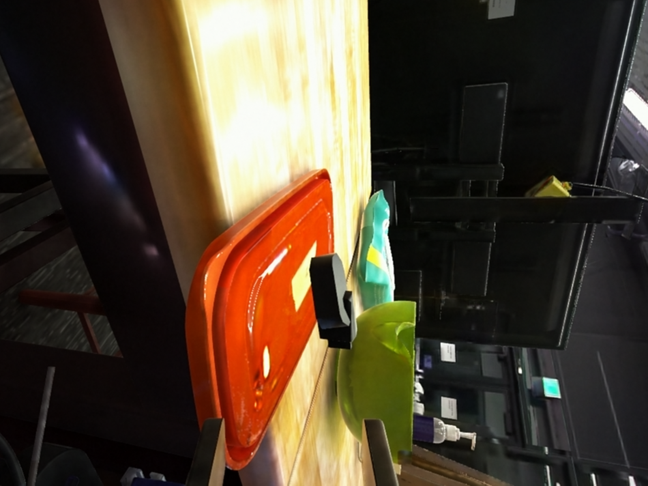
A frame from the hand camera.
pointing line of jaws within 0.5 in of the red plastic lid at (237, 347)
nope
Tell me how far into the scene the red plastic lid sits, measured from the camera.
6.8 in
nearest to the jaws — pixel (198, 80) or pixel (293, 84)?
pixel (198, 80)
Sideways move to line up with pixel (198, 134), please.
left: 1.7 in
From the hand camera, give pixel (198, 134)'s vertical offset from the gripper centerline.
up: 4.1 in
Moving forward 1.2 in along where it's aimed, does the hand stay short of pixel (198, 134)?
yep
